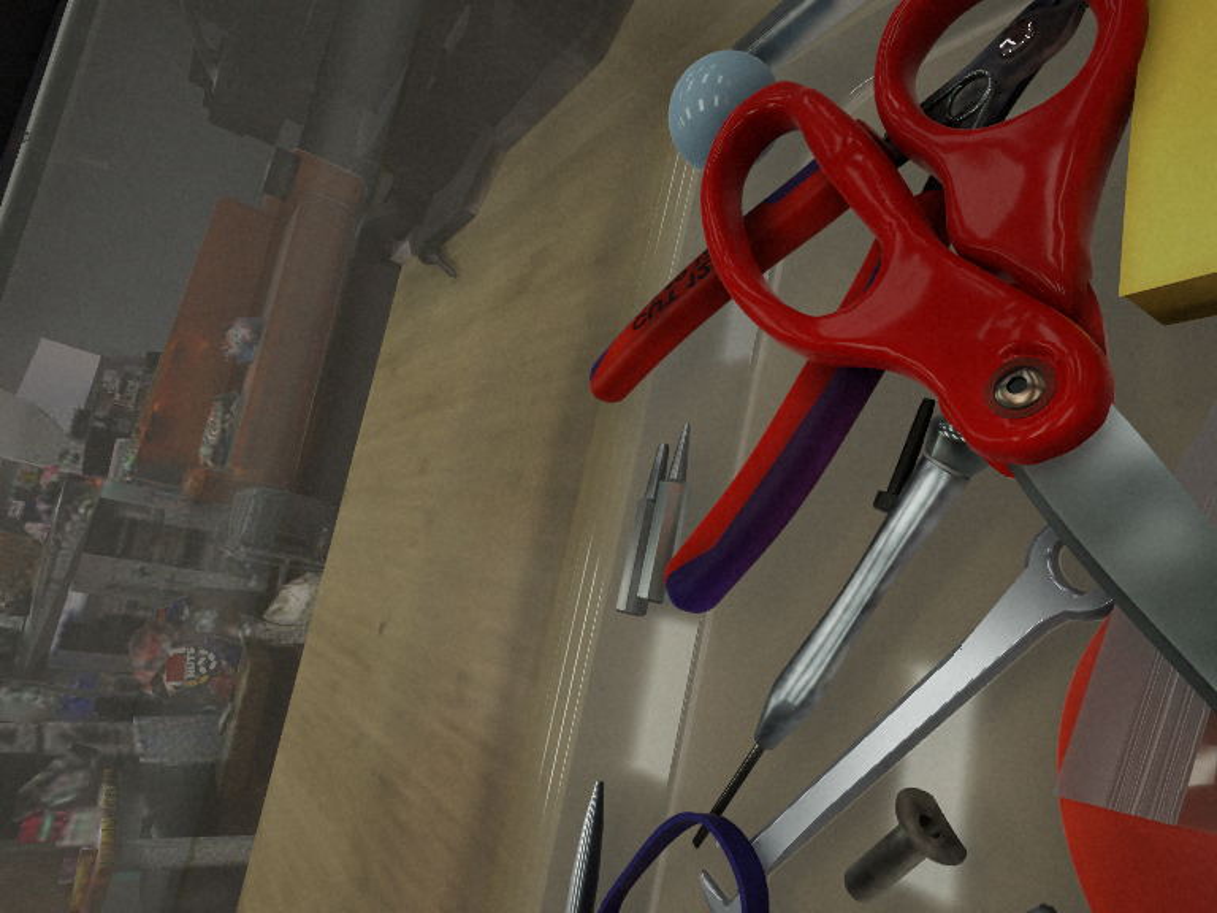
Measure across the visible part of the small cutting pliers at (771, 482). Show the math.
Actual size: about 1.3 cm
Edge pixels: (744, 464), (802, 503)
Apparent size = sqrt((802 - 744)^2 + (503 - 464)^2) = 70 px
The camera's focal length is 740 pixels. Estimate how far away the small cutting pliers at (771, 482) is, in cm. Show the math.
Distance from the camera = focal length * actual size / apparent size = 740 * 1.3 / 70 = 13.7 cm
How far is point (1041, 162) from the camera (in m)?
0.10
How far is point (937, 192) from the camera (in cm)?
12.2
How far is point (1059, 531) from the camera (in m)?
0.09
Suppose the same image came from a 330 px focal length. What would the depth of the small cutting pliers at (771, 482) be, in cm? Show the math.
Distance from the camera = focal length * actual size / apparent size = 330 * 1.3 / 70 = 6.1 cm
